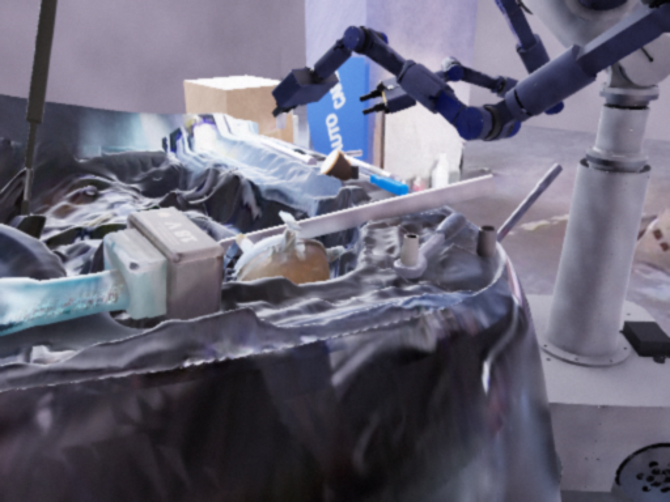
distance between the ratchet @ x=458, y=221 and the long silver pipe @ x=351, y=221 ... 181 millimeters.
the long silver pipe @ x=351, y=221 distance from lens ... 960 millimeters.
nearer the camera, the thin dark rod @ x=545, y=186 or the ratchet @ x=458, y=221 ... The ratchet.
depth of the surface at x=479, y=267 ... 773 millimeters.
